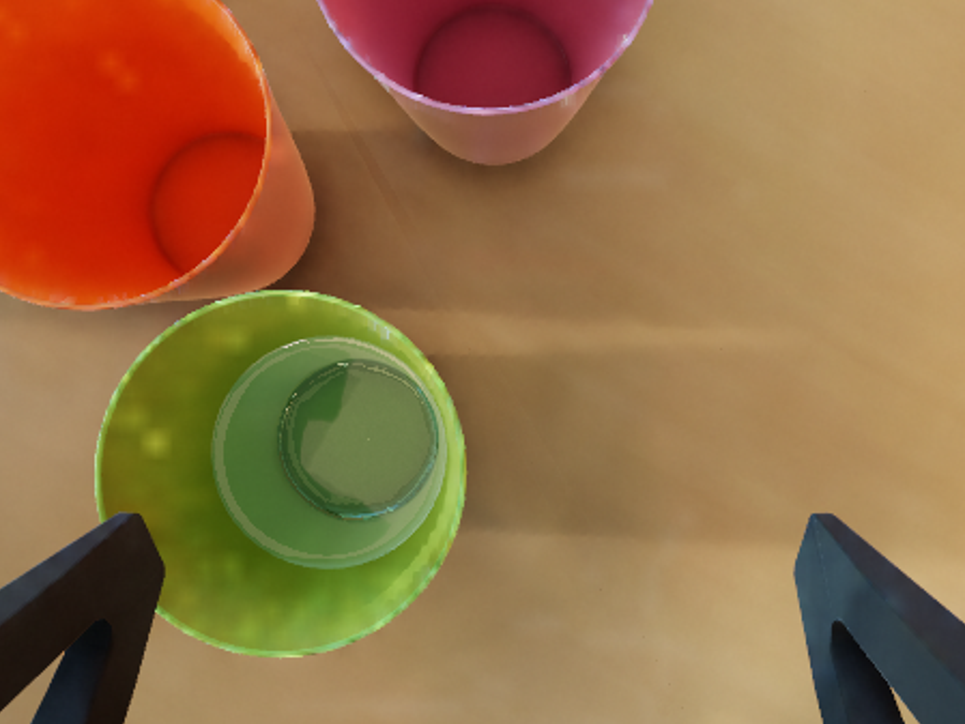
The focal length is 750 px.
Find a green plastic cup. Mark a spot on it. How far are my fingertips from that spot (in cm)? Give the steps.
Where the fingertips would meet: pixel (477, 540), depth ≈ 11.4 cm
Green plastic cup: pixel (355, 462), depth ≈ 19.7 cm
Forward = object depth − fingertip depth = 19.7 − 11.4 = 8.3 cm
Right of the fingertips ≈ -3.9 cm
Down from the fingertips ≈ -0.1 cm
Distance = √(forward² + right² + down²) = √(8.3² + (-3.9)² + (-0.1)²) = 9.2 cm
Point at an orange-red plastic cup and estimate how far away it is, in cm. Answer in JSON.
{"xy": [145, 179], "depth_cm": 22.9}
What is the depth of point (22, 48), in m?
0.171
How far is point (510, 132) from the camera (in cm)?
18.2
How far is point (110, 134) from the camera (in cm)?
20.9
